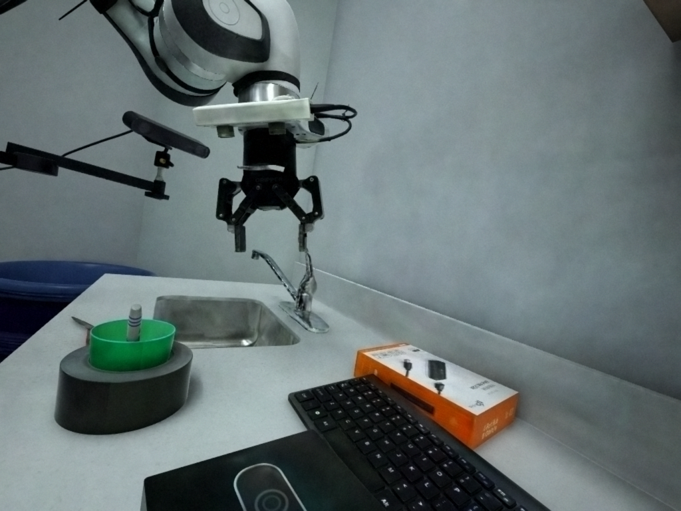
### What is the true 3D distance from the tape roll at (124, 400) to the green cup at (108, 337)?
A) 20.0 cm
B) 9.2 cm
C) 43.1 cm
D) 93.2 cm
B

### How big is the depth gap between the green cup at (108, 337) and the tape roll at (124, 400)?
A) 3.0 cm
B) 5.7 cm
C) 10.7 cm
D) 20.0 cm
B

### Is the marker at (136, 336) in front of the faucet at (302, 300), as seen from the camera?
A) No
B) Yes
B

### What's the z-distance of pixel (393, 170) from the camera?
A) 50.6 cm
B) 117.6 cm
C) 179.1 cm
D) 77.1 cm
D

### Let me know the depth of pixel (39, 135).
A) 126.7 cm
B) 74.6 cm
A

